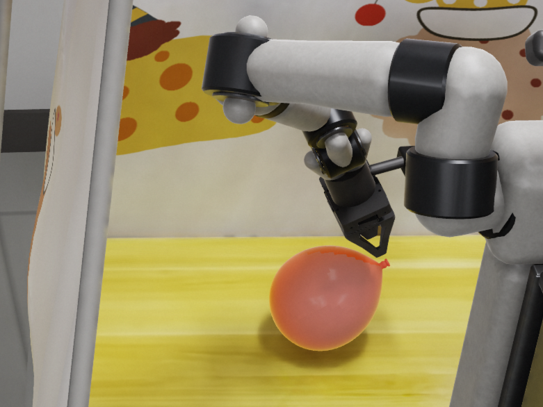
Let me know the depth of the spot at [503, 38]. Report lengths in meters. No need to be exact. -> 3.3
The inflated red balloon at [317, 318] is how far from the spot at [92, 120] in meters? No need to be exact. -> 0.7
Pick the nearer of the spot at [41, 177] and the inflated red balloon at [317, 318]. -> inflated red balloon at [317, 318]
